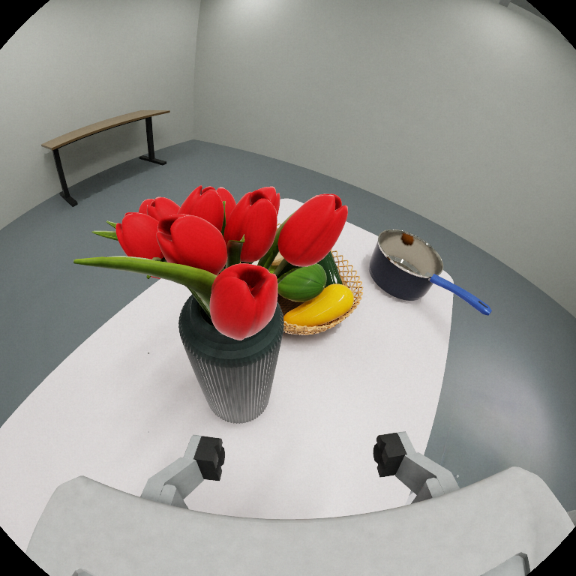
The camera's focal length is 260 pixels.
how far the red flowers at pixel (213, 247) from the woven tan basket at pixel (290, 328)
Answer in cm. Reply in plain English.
As the crow flies, the red flowers at pixel (213, 247) to the woven tan basket at pixel (290, 328) is 28.7 centimetres.
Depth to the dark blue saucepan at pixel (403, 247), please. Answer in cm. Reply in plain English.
The camera is separated from the dark blue saucepan at pixel (403, 247) by 61.8 centimetres.
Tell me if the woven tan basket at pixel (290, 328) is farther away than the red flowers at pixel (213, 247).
yes
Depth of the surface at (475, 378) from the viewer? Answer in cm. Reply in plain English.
The distance from the camera to the surface at (475, 378) is 124.5 centimetres.
